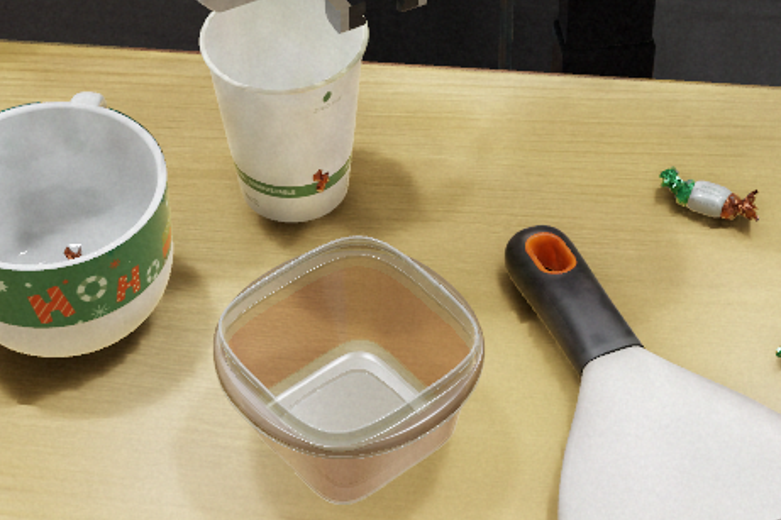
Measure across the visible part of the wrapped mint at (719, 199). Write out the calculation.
Real size ≈ 5.5 cm
Opposite edges: (660, 182), (756, 210)
Size in pixels = √((756 − 660)² + (210 − 182)²) = 100 px
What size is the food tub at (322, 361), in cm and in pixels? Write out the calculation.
Real size ≈ 12.0 cm
Opposite edges: (269, 270), (440, 448)
Size in pixels = √((440 − 269)² + (448 − 270)²) = 247 px
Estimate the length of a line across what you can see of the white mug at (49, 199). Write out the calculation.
Real size ≈ 13.6 cm
Opposite edges: (18, 105), (99, 348)
Size in pixels = √((99 − 18)² + (348 − 105)²) = 256 px
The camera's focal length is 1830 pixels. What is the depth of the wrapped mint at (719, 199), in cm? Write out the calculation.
Distance from the camera = focal length × real size ÷ size in pixels = 1830 × 5.5 ÷ 100 = 100.7 cm
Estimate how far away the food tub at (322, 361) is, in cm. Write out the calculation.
Distance from the camera = focal length × real size ÷ size in pixels = 1830 × 12.0 ÷ 247 = 88.9 cm
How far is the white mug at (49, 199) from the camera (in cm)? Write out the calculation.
Distance from the camera = focal length × real size ÷ size in pixels = 1830 × 13.6 ÷ 256 = 97.2 cm
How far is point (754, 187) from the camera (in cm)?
103.7
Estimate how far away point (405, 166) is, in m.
1.049
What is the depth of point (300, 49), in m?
1.014
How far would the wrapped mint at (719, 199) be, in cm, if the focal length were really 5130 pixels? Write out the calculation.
Distance from the camera = focal length × real size ÷ size in pixels = 5130 × 5.5 ÷ 100 = 282.1 cm
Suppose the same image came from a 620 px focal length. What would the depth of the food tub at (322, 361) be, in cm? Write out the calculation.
Distance from the camera = focal length × real size ÷ size in pixels = 620 × 12.0 ÷ 247 = 30.1 cm
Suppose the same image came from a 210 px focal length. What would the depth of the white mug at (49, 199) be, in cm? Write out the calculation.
Distance from the camera = focal length × real size ÷ size in pixels = 210 × 13.6 ÷ 256 = 11.2 cm
